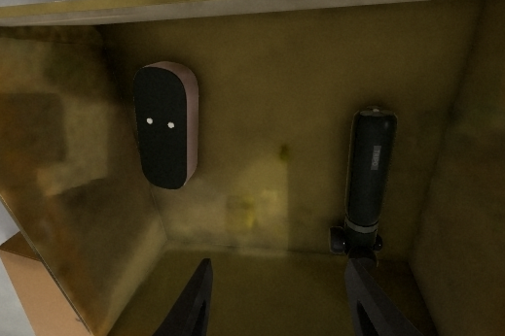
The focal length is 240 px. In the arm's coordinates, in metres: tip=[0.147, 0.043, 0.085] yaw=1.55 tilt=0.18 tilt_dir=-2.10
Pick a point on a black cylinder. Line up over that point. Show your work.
Black cylinder: pixel (368, 201)
Spot straight below the gripper: (292, 147)
Offset right in the picture ~ 0.064 m
Offset up in the picture ~ -0.027 m
Picture right, in the arm's axes = (cos(yaw), sin(yaw)) = (cos(1.55), sin(1.55)) = (0.021, 1.000)
Picture up, in the arm's axes = (-sin(yaw), cos(yaw)) = (-1.000, 0.021)
Move = offset right * picture right + offset up * picture up = 0.064 * (0.021, 1.000) + (-0.027) * (-1.000, 0.021) = (0.028, 0.063) m
Goal = tip + move = (0.147, 0.043) + (0.028, 0.063) = (0.175, 0.106) m
Length of the move = sqrt(0.028**2 + 0.063**2) = 0.069 m
Already lined up (within 0.02 m)? 0.069 >= 0.02, so no
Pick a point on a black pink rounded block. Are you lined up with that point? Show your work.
Black pink rounded block: pixel (160, 127)
Spot straight below the gripper: (292, 147)
Offset right in the picture ~ -0.107 m
Offset up in the picture ~ 0.024 m
Picture right, in the arm's axes = (cos(yaw), sin(yaw)) = (cos(1.55), sin(1.55)) = (0.021, 1.000)
Picture up, in the arm's axes = (-sin(yaw), cos(yaw)) = (-1.000, 0.021)
Move = offset right * picture right + offset up * picture up = -0.107 * (0.021, 1.000) + 0.024 * (-1.000, 0.021) = (-0.026, -0.106) m
Goal = tip + move = (0.147, 0.043) + (-0.026, -0.106) = (0.121, -0.063) m
Length of the move = sqrt((-0.026)**2 + (-0.106)**2) = 0.109 m
Lined up (within 0.02 m)? 0.109 >= 0.02, so no
